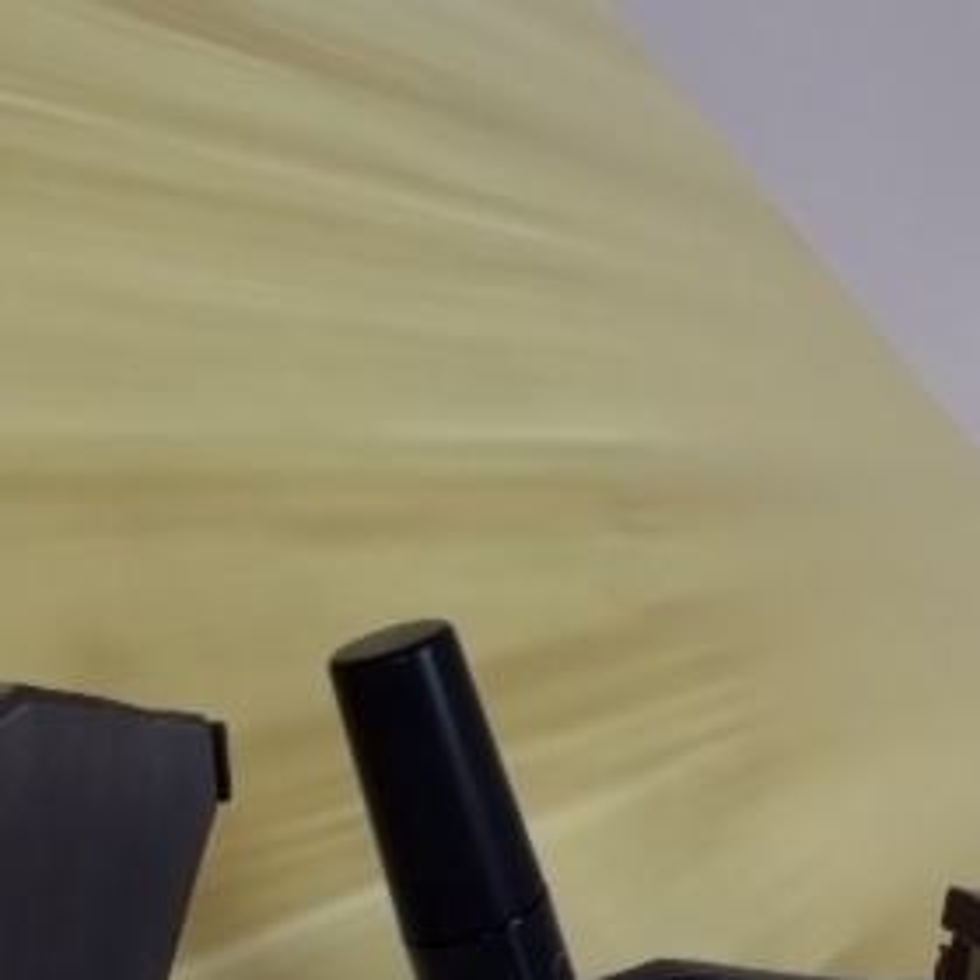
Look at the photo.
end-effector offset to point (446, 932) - Left: 1.8 cm, down: 4.1 cm, forward: 4.9 cm.
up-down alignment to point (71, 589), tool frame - Down: 6.4 cm.
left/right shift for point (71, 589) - Left: 12.9 cm.
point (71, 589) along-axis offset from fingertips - 24.1 cm.
